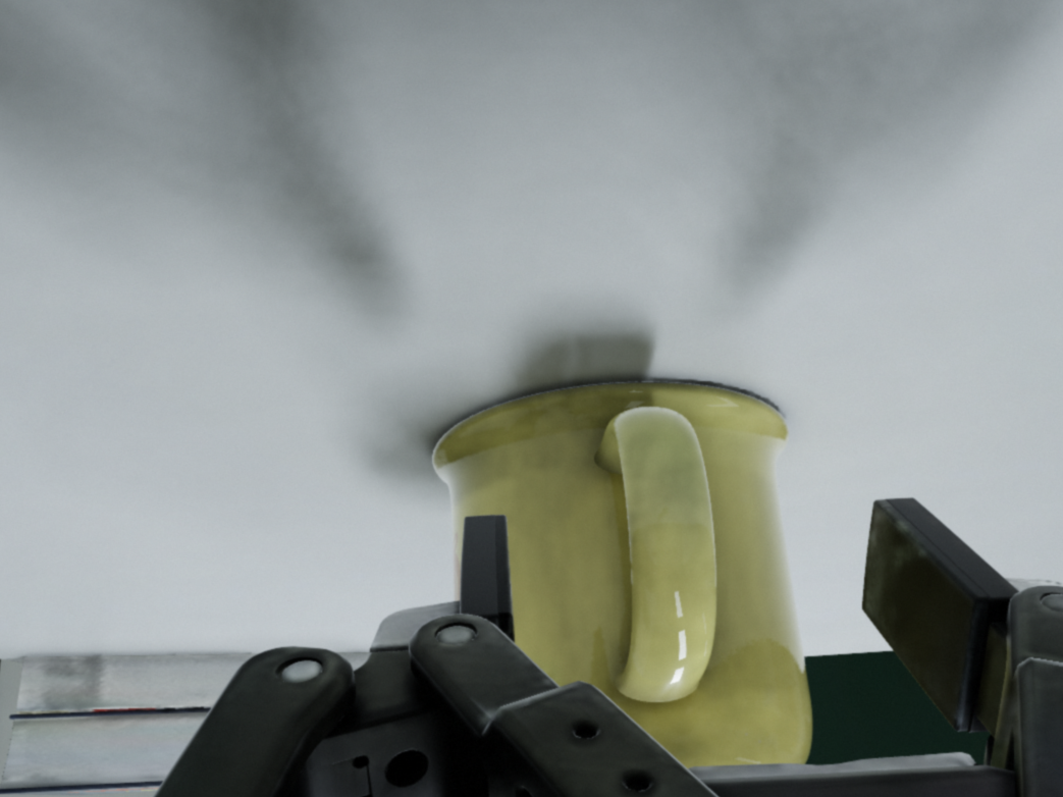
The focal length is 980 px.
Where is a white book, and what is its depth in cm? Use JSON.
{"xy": [182, 672], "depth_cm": 59.0}
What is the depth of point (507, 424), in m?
0.233
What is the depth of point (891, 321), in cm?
20.3
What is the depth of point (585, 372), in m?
0.220
